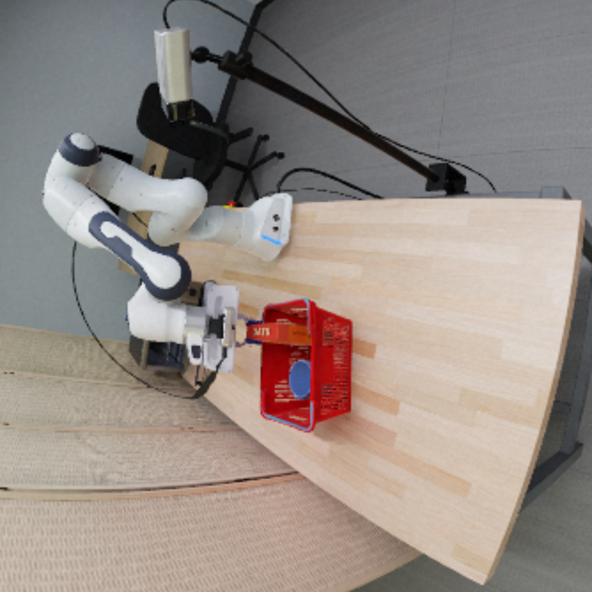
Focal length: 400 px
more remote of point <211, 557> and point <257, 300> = point <257, 300>
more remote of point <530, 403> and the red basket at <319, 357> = red basket at <319, 357>
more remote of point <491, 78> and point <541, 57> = point <491, 78>
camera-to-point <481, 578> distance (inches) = 23.5
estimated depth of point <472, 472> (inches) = 26.3
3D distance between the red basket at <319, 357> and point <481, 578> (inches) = 23.2
